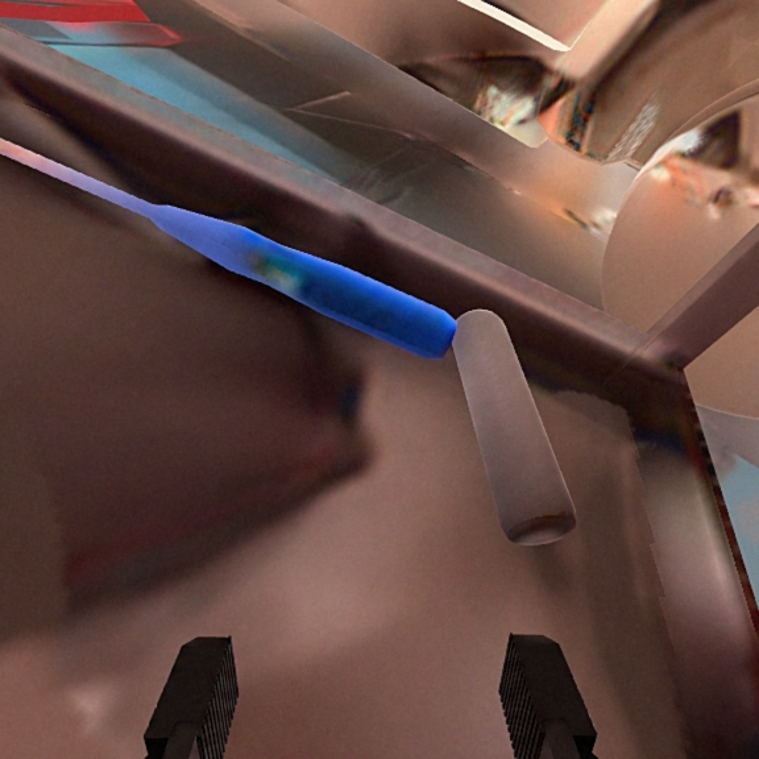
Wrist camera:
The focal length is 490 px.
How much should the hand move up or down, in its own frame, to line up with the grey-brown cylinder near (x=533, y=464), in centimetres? Down: 3.5 centimetres
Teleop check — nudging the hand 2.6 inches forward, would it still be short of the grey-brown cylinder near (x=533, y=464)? Yes
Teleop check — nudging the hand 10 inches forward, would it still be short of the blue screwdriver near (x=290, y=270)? No
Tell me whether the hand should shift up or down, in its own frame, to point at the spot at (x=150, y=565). Down
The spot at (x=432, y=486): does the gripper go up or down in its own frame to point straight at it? Down
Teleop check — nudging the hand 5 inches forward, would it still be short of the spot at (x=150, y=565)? No
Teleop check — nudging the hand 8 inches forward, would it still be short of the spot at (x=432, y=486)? No
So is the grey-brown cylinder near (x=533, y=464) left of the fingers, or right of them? Right
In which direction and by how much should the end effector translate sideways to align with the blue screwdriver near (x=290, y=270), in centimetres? Left: 4.4 centimetres
